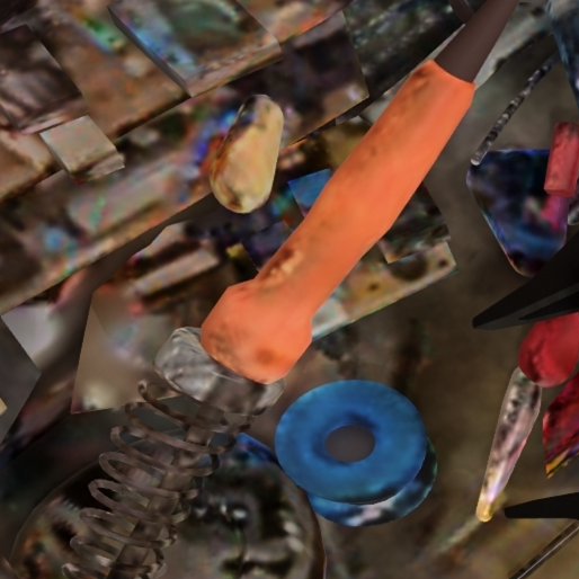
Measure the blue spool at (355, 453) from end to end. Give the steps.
Physical span ≈ 4.8 cm
Endpoints: (303, 488), (418, 412)
Span in pixels = √((418 - 303)² + (488 - 412)²) = 138 px
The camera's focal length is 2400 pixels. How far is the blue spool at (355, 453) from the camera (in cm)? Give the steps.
Distance from the camera = focal length × physical span / span in pixels = 2400 × 4.8 / 138 = 83.5 cm
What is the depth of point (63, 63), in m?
0.777
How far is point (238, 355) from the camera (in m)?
0.732
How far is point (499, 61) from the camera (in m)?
0.892
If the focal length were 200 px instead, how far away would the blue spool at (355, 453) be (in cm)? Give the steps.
Distance from the camera = focal length × physical span / span in pixels = 200 × 4.8 / 138 = 7.0 cm
